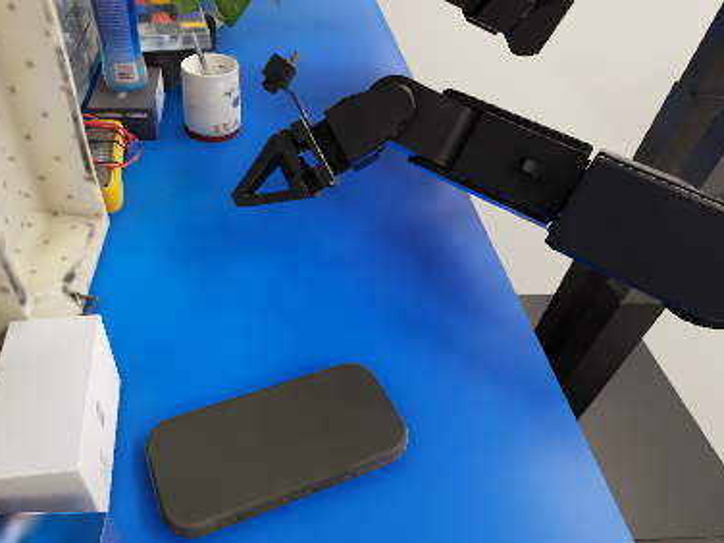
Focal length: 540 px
Operator: Need the white mug at (x=210, y=99)'s length.
Robot: approximately 0.122 m
Operator: If I'm looking through this camera, how far away is the white mug at (x=210, y=99)?
Robot: approximately 0.763 m
Operator: The dark grey case at (x=299, y=457) to the white mug at (x=210, y=99), how far?
Robot: approximately 0.543 m
Operator: What size is the dark grey case at (x=299, y=457) along its longest edge?
Robot: approximately 0.209 m
Operator: Which one is farther, camera-wise: the white carton at (x=25, y=422) or the blue drink bottle at (x=122, y=64)?
Robot: the blue drink bottle
Operator: Tell me the width of the white mug at (x=210, y=99) in the real world.
Robot: approximately 0.081 m
